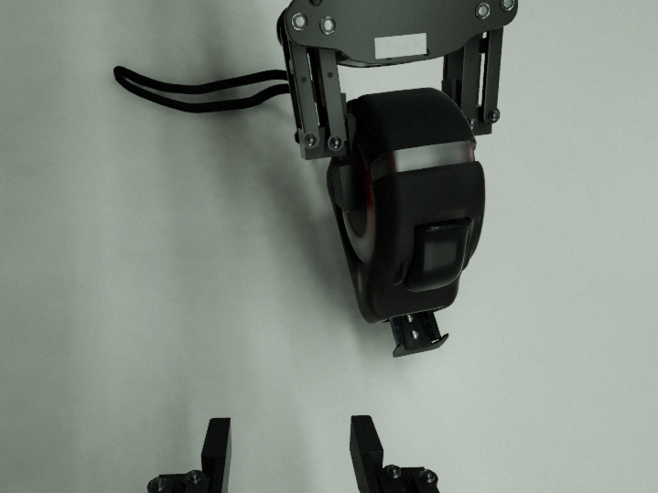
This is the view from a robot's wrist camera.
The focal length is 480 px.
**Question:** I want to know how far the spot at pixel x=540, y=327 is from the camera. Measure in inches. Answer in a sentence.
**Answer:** In this image, the depth of the spot at pixel x=540, y=327 is roughly 10.5 in.

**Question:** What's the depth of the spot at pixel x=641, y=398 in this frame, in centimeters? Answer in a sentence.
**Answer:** Looking through the camera, the spot at pixel x=641, y=398 is about 25.8 cm away.

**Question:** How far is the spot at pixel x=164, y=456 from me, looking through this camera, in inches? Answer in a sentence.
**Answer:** The estimated depth of the spot at pixel x=164, y=456 from the camera is 8.5 in.

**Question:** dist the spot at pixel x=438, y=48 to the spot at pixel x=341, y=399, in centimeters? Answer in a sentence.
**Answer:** A straight line from the spot at pixel x=438, y=48 to the spot at pixel x=341, y=399 would be 16.3 cm long.

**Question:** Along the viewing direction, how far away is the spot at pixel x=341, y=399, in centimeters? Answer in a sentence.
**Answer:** From the lens, the spot at pixel x=341, y=399 is about 23.8 cm away.

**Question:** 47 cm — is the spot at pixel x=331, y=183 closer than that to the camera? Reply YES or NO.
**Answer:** YES

